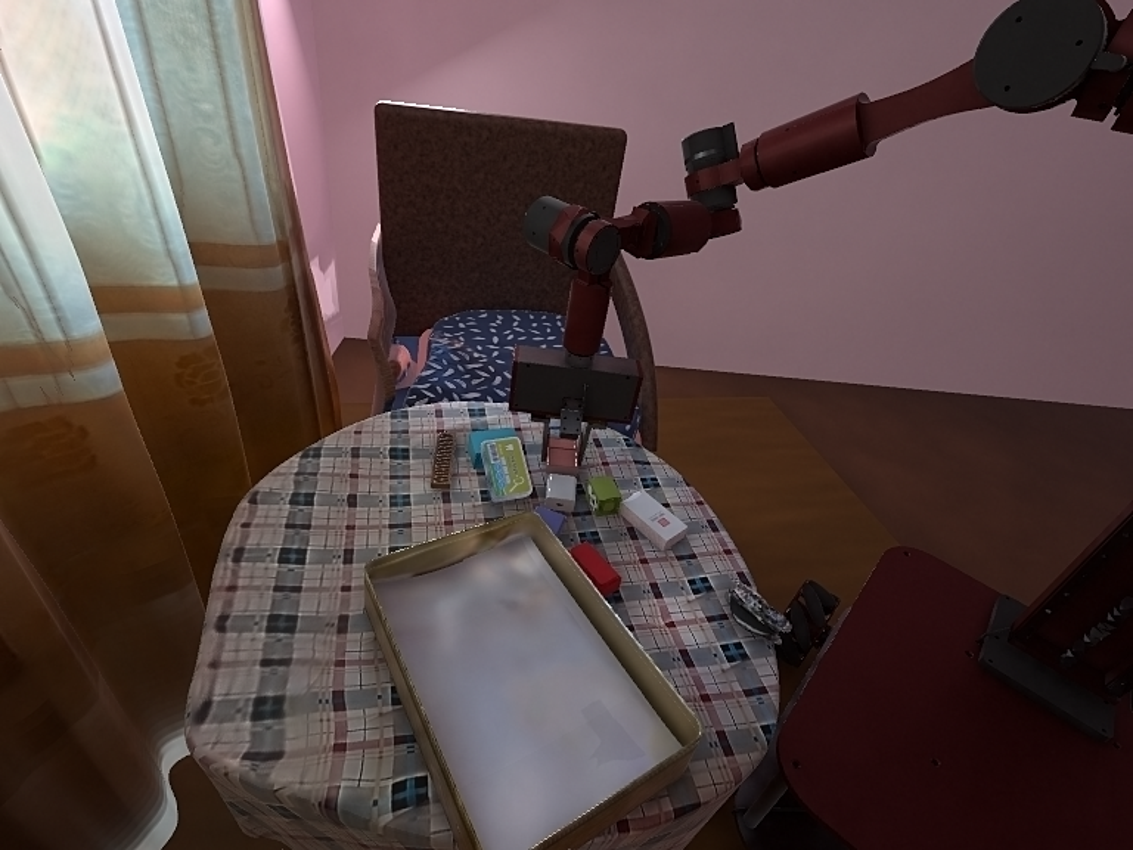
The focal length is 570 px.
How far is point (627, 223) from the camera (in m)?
0.691
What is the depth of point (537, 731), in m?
0.493
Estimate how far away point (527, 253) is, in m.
1.299
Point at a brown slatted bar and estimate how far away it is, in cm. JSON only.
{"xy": [438, 470], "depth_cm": 75.3}
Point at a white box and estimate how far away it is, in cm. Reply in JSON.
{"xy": [645, 517], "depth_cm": 71.9}
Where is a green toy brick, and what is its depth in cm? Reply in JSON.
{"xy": [605, 495], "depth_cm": 72.4}
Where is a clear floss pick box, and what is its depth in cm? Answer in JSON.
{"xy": [505, 471], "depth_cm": 73.3}
